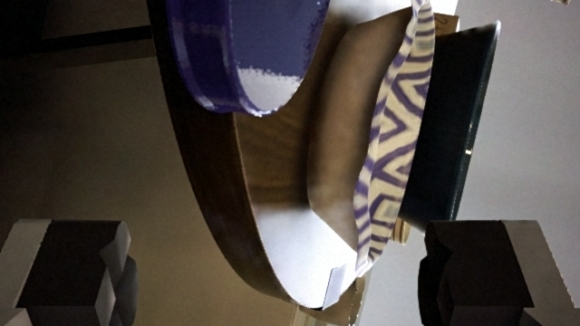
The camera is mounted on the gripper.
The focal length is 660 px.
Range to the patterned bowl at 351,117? 11.4 inches
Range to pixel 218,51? 6.5 inches
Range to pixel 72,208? 52.0 inches
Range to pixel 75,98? 53.4 inches
